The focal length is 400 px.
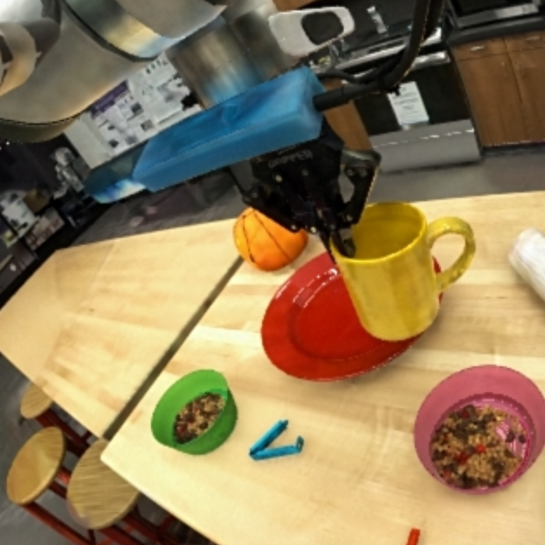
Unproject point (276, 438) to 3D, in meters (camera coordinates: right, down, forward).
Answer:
(0.008, 0.190, 0.436)

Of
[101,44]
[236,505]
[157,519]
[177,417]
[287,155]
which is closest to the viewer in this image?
[101,44]

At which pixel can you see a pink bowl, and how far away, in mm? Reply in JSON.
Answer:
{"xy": [455, 396], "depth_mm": 346}

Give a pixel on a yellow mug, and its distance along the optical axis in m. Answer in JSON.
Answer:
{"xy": [394, 238], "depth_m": 0.381}

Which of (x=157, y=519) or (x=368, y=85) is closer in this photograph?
(x=368, y=85)

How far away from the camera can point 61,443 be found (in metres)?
1.147

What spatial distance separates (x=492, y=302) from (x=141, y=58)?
0.436m

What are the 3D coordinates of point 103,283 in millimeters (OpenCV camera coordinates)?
(-500, 30, 1117)

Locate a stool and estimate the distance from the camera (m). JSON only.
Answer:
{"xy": [30, 469], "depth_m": 1.107}

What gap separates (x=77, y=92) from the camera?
0.599 feet

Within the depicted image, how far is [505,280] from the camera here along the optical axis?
0.443 metres

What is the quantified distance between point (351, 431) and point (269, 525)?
0.130 m

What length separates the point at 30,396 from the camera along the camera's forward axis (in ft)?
4.996

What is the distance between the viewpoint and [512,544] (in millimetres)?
231

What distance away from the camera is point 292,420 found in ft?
1.464

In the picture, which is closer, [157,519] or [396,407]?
[396,407]

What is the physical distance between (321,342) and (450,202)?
1.065ft

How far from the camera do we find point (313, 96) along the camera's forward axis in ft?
0.615

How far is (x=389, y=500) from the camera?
1.043 feet

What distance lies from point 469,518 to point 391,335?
7.14 inches
